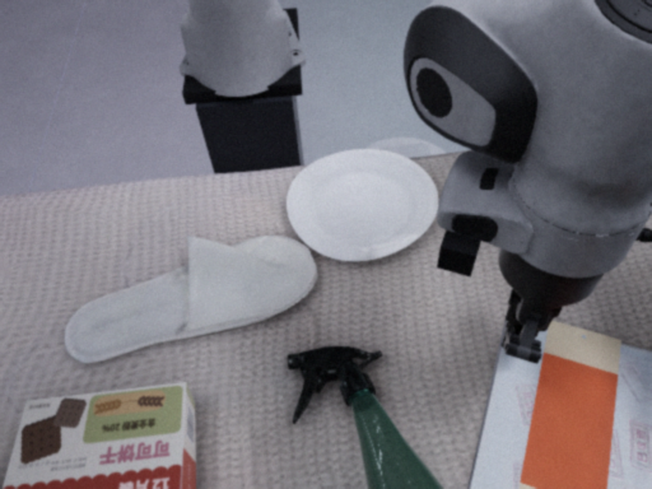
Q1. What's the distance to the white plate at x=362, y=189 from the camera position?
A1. approx. 70.8 cm

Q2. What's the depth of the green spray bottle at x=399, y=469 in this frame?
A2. approx. 44.7 cm

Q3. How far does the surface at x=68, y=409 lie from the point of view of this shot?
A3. approx. 50.6 cm

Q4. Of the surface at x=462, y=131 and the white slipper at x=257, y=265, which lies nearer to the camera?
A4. the surface at x=462, y=131

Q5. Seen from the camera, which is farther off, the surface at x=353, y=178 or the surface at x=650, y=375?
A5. the surface at x=353, y=178

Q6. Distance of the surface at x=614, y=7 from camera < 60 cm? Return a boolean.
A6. true

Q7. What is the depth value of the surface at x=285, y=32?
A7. approx. 80.4 cm

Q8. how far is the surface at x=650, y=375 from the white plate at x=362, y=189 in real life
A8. approx. 36.2 cm

